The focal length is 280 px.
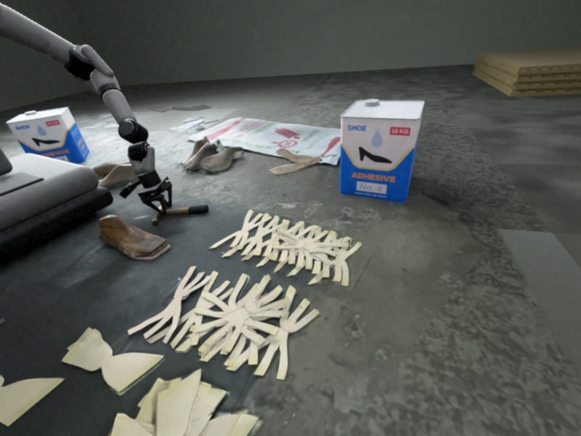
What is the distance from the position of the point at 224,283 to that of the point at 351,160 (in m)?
0.55

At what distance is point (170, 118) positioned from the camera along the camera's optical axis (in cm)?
223.2

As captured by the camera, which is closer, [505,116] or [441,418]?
[441,418]

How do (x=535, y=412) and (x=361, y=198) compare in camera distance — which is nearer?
(x=535, y=412)

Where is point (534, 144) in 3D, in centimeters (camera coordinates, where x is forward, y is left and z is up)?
(122.0, -104.7, 31.6)

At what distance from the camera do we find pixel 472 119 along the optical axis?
5.163 ft

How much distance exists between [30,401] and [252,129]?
1501 millimetres

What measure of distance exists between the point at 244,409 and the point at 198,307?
23.8 centimetres

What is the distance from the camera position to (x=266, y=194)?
3.457ft

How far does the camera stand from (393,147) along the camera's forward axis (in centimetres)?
84.6

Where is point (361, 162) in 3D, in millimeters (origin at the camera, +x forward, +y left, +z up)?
(914, -227, 178)

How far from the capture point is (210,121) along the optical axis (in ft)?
6.64

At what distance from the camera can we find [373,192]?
952 mm

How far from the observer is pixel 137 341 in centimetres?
57.5

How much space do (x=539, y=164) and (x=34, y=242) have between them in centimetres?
172.8

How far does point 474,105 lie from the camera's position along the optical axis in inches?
71.11

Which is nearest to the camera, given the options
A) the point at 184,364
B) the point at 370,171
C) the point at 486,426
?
the point at 486,426

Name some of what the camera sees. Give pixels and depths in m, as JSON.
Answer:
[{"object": "shoe adhesive can", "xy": [377, 154], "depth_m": 0.878}, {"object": "cream strap", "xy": [289, 326], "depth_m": 0.571}]
